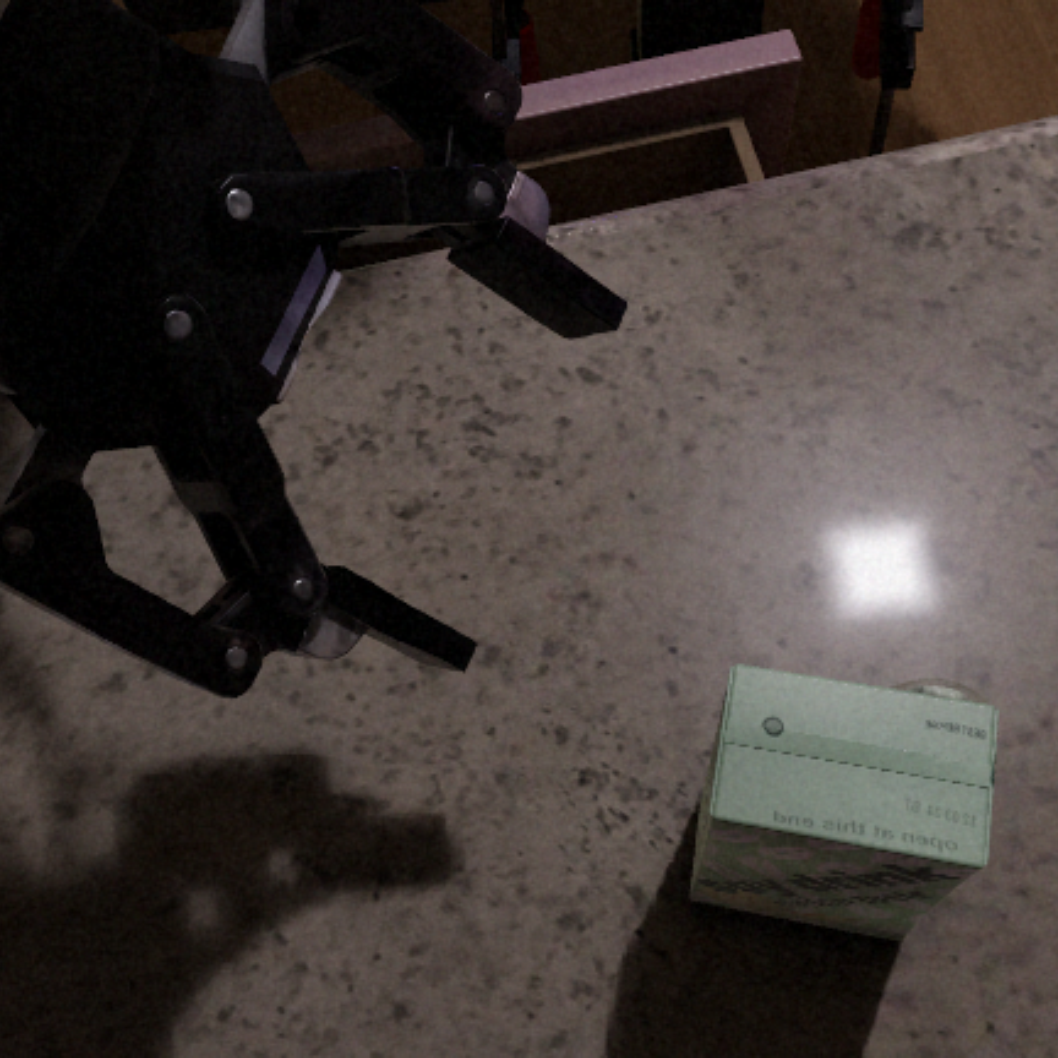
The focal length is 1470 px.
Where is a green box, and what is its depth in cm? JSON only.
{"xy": [914, 755], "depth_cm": 34.7}
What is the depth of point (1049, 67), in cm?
160.9
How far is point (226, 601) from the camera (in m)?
0.30
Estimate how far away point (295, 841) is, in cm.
46.8
